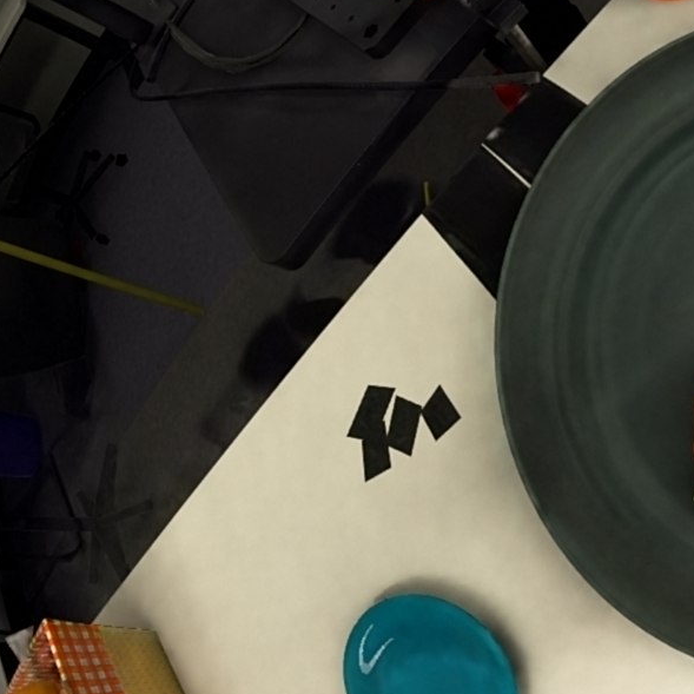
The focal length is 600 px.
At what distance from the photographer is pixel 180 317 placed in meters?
1.878

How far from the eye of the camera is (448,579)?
0.266m

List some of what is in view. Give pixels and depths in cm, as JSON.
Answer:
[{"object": "small teal saucer", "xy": [450, 681], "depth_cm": 25.0}]

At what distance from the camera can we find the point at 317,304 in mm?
1472

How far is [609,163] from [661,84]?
4.2 cm

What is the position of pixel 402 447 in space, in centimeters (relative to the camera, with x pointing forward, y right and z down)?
(29.6, 2.7, 5.1)

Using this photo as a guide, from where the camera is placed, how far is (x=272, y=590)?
1.116 feet

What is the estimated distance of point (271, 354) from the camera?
5.097 ft

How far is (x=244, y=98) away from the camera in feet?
1.337

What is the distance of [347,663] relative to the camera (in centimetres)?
28.1

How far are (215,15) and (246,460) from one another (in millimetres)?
386

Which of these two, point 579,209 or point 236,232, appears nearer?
point 579,209

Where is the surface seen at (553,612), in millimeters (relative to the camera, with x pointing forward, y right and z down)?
(230, 87, 116)

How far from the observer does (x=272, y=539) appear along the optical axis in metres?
0.346

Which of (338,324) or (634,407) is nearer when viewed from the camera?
(634,407)

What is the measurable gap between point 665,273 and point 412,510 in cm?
16.3

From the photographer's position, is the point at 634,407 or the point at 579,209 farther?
the point at 579,209

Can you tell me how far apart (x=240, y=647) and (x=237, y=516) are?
0.289 ft
